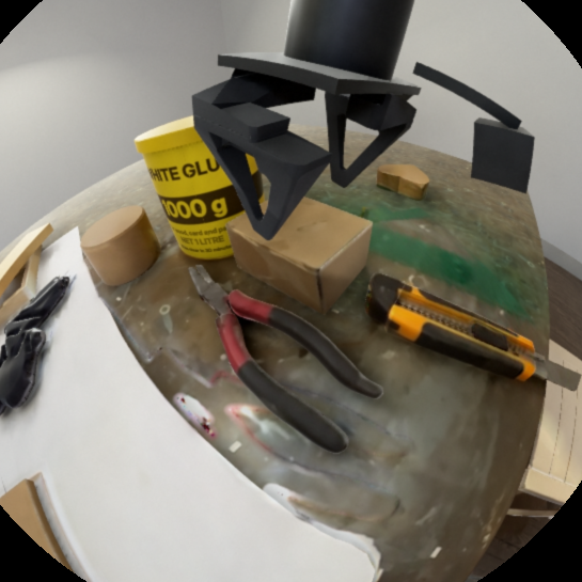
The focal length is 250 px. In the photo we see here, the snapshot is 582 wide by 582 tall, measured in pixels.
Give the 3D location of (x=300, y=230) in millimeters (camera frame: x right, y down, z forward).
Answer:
(7, -44, 180)

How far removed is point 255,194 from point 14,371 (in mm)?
275

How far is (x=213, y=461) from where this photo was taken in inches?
4.43

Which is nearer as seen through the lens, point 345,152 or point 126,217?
point 126,217

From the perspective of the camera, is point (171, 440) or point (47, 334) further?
point (47, 334)

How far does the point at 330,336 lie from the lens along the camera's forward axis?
0.172m

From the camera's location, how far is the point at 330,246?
165 millimetres

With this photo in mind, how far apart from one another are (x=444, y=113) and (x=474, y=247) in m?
1.820

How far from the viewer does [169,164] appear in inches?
6.34

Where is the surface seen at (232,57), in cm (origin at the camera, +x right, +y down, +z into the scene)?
(-2.4, -9.8, 7.1)

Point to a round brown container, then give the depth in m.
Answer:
(137, 245), 0.210 m

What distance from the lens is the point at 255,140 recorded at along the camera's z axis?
77mm

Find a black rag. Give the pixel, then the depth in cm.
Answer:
[25, 347], 14.5 cm

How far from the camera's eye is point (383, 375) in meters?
0.149

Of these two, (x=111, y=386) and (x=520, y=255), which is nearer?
(x=111, y=386)

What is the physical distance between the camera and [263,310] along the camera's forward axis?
0.171 metres

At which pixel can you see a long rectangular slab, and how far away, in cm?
[12,265], 21.6 cm

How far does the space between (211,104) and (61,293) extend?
0.281 meters

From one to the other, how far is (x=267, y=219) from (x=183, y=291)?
125mm

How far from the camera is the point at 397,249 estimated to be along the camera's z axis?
9.09 inches
